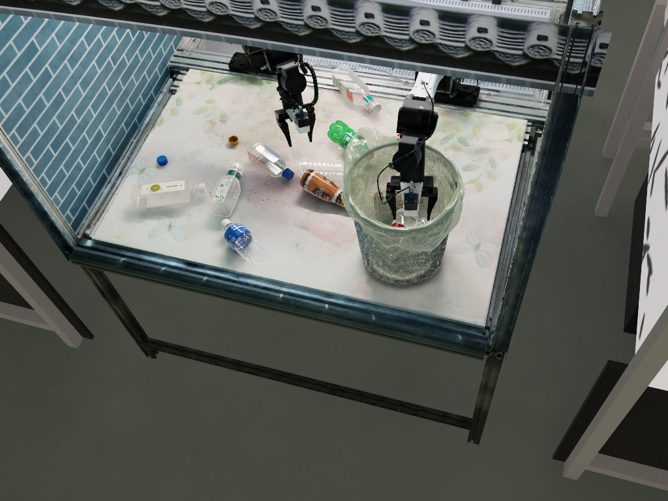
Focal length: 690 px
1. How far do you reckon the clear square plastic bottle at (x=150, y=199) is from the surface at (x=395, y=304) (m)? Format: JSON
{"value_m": 0.75}
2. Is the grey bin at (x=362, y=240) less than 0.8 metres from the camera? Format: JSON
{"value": false}
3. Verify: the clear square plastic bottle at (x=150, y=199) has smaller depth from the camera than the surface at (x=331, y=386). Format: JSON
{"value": true}
